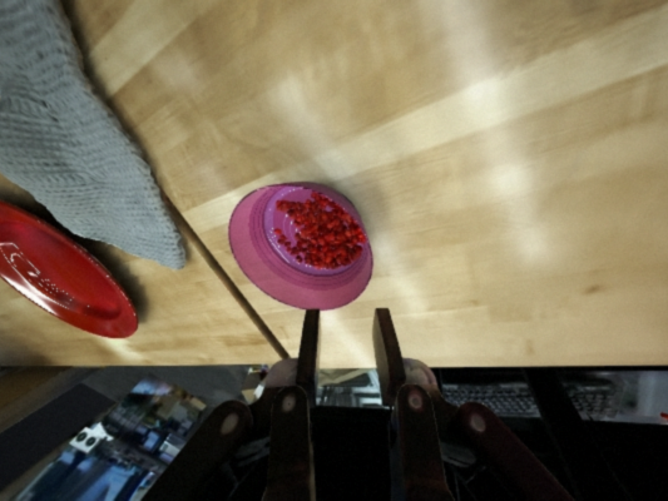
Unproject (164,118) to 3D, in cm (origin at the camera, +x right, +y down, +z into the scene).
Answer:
(-14.2, -11.1, 19.6)

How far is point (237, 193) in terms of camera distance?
0.219 m

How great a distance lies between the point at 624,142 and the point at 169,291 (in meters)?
0.471

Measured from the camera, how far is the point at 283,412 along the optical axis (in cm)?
7.5

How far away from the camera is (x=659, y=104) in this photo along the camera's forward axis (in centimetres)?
12.5

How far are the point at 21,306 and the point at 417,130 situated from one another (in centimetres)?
81.5

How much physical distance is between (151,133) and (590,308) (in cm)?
41.4

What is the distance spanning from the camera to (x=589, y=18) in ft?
0.378

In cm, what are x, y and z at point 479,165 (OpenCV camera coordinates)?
(10.1, -5.9, 16.1)

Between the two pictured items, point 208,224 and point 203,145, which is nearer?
point 203,145

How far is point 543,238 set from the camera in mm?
178

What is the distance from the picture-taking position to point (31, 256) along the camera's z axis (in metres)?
0.363

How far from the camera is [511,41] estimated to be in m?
0.126

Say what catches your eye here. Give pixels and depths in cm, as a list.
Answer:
- grey knitted animal (83, 148): 21.3 cm
- pink bowl (321, 289): 23.0 cm
- red plate (60, 272): 36.7 cm

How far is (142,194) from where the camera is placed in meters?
0.231

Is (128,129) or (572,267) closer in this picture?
(572,267)

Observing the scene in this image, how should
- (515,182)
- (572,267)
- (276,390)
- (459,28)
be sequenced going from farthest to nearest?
1. (572,267)
2. (515,182)
3. (459,28)
4. (276,390)

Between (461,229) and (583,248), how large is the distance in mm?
87
